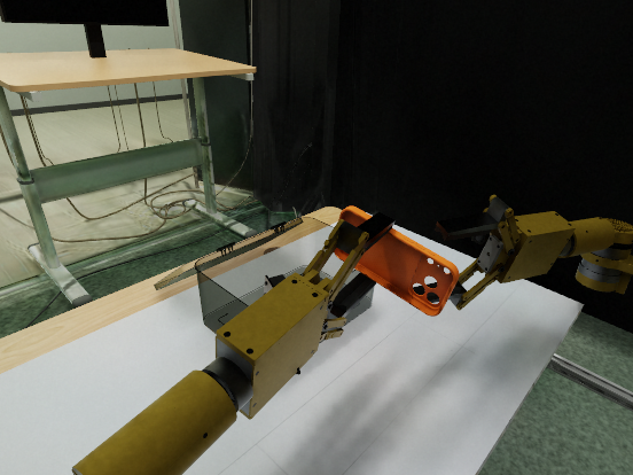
- Which sits closer to the camera, the point at [299, 39] or the point at [616, 363], in this frame?
- the point at [616, 363]
- 70cm — is the orange phone case at [397, 262] closer than that to the camera?
- yep
- Which has the larger distance to the camera, the point at [625, 373] or the point at [487, 309]?
- the point at [625, 373]
- What's farther from the viewpoint: the point at [55, 327] or the point at [497, 210]?
- the point at [55, 327]
- At what distance from the camera does the point at [101, 389] appear?
- 53.8cm
- Please estimate how far the point at [625, 373] lies from the point at [487, 309].
- 111.3cm
